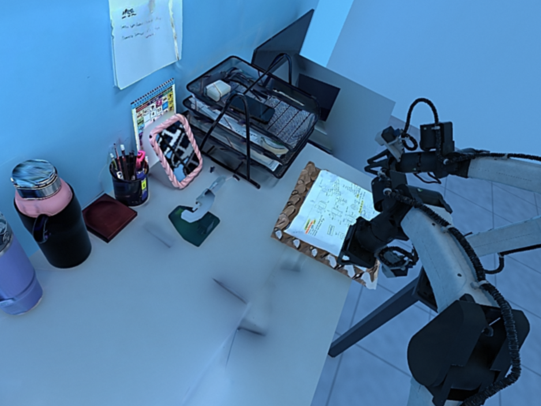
Estimate how far from the lens the black mesh document tray located at column 278, row 131 is. Tell me briefly.

About 94.0 cm.

How much farther off is the pink framed mirror located at column 179, row 149 than the purple tumbler located at column 14, row 270? Answer in a sentence.

It's 38.0 cm farther away.

Say how far the black bottle located at column 59, row 219 is from the pink framed mirror located at column 179, row 149. Tell me briefly.

Around 38.8 cm.

Which one is farther, camera-wise: the dark red-brown coaster located at column 106, row 222 or the black bottle located at column 59, row 219? Answer in a sentence.

The more distant is the dark red-brown coaster.

Check whether the distance from the camera to the micrometer stand located at column 190, row 218 exceeds 180 cm.

No.

distance from camera to pixel column 188, row 236? Tell me briefly.

About 80.9 cm from the camera.

Which is nearer in depth, pixel column 392, row 311 or pixel column 395, row 215? Tell me briefly.

pixel column 395, row 215

Is it pixel column 213, row 229 or pixel column 436, row 359 that's closer to the camera? Tell me briefly.

Should be pixel column 436, row 359.

